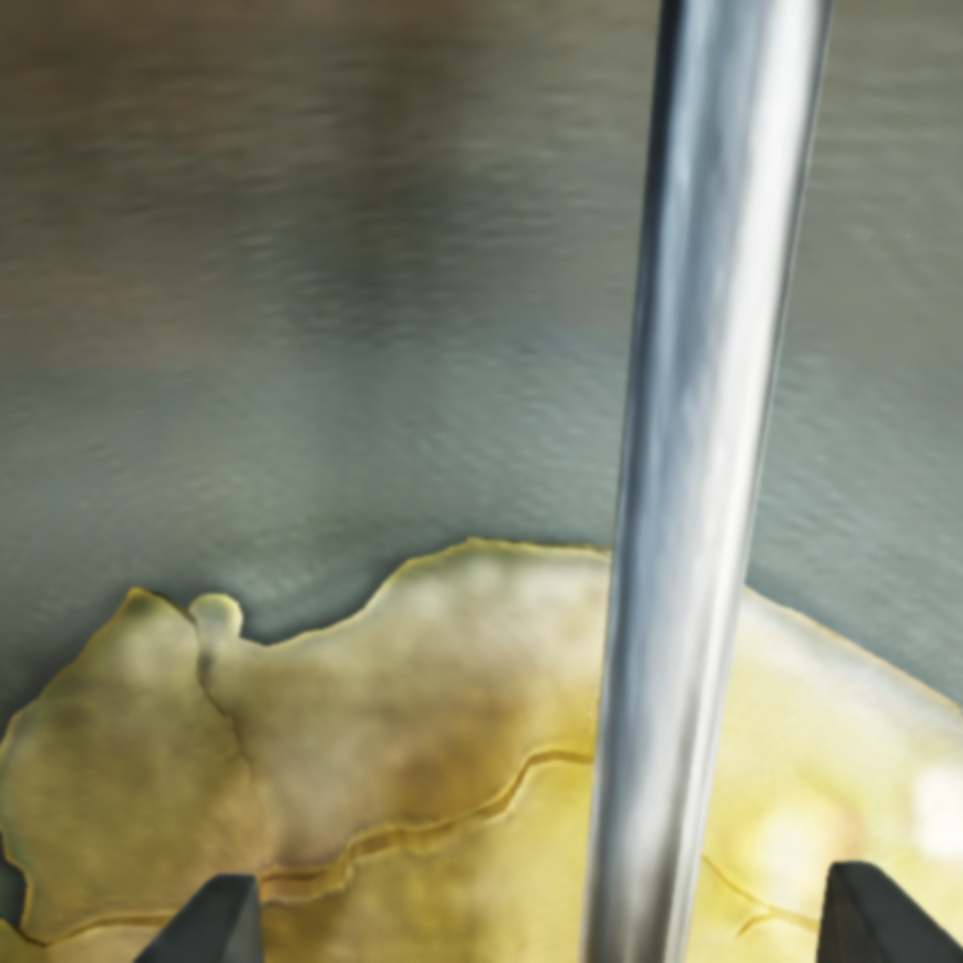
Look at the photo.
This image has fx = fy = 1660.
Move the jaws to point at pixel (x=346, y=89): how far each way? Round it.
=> Left: 1 centimeter; up: 5 centimeters.
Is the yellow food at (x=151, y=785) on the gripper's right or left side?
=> Left.
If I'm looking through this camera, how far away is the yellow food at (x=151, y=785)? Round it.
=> Approx. 19 centimeters.
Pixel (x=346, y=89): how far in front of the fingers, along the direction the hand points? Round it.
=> Approx. 4 centimeters.
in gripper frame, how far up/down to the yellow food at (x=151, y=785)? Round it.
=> It's 4 centimeters down.
